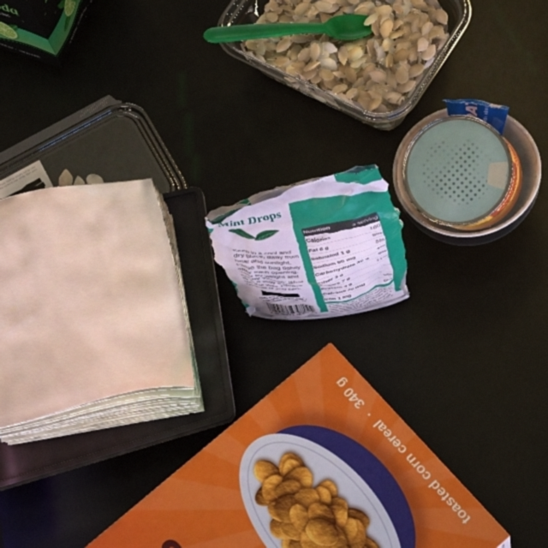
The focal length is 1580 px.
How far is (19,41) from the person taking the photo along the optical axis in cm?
140.2

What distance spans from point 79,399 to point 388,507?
24.5cm

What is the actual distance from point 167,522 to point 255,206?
0.803ft

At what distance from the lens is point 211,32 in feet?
4.323

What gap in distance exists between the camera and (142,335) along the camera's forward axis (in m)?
1.202

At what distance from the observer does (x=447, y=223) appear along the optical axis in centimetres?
121.1

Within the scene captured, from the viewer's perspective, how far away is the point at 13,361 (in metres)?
1.211

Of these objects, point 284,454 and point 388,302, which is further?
point 388,302

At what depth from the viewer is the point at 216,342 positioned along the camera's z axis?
48.89 inches

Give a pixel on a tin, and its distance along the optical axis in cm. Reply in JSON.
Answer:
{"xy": [467, 172], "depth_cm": 120.8}

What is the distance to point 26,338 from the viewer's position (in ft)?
3.992

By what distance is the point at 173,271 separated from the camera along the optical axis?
1.217 m

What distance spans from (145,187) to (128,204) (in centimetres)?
2.0

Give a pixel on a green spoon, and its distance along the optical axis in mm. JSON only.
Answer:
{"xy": [349, 30], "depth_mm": 1345}

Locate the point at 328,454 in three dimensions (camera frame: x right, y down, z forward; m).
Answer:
(0.040, 0.134, 1.174)

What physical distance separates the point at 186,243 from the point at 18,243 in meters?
0.135

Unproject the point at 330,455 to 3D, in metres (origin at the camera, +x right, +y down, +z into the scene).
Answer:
(0.042, 0.135, 1.173)

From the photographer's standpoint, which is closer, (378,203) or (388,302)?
(378,203)

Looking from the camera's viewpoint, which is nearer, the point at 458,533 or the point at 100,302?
the point at 458,533

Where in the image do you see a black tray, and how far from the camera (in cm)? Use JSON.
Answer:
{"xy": [37, 458], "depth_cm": 122.6}
